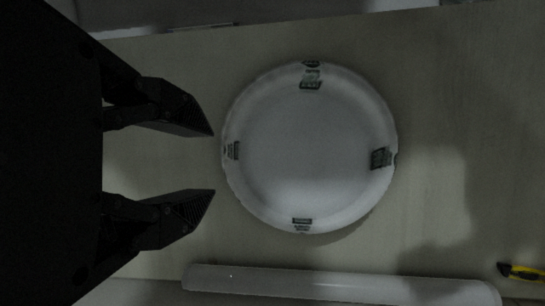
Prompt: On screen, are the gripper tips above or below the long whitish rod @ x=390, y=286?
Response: The gripper tips appear above the long whitish rod @ x=390, y=286 in the camera image.

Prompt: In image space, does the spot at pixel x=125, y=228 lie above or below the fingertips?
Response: In the photo, the spot at pixel x=125, y=228 is below the fingertips.

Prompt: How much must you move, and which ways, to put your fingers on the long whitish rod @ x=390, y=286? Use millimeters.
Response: Head 198 mm to the right, 160 mm down and 130 mm forward.

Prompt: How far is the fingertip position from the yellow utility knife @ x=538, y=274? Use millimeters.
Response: Estimated at 435 mm.

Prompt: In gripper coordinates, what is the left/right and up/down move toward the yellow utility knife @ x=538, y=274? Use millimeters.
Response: The in-plane displacement from the gripper axis to the yellow utility knife @ x=538, y=274 amounts to 382 mm to the right and 141 mm down.

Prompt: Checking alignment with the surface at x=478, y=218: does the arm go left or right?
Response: Right, I think.

